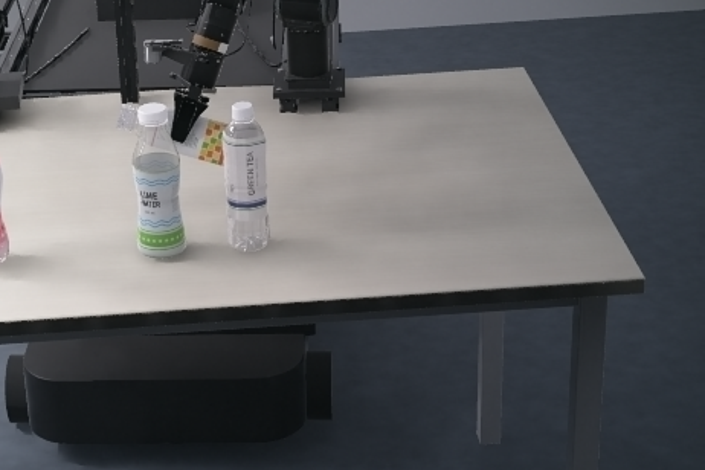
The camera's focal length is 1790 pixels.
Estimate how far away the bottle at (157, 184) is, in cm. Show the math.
True size: about 20.2 cm
Endpoints: (154, 123), (162, 257)
Size in the image = sqrt((162 - 154)^2 + (257 - 123)^2) = 134 px
Depth = focal length * true size / size in the image = 1790 * 20.2 / 134 = 269.8 cm
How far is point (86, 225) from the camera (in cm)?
272.7
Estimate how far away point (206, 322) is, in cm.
248.5
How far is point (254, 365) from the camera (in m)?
3.42
